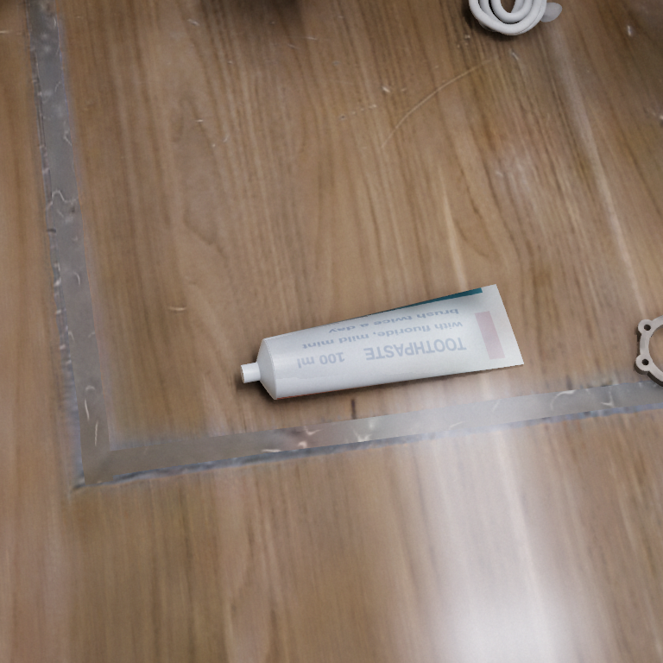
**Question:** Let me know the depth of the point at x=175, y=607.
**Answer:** It's 755 mm away.

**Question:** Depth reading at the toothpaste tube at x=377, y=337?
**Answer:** 805 mm, roughly.

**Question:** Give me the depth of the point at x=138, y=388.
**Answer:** I'd estimate 814 mm.

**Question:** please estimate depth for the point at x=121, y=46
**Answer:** About 927 mm from the camera.

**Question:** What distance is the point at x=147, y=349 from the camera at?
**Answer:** Estimated at 826 mm.

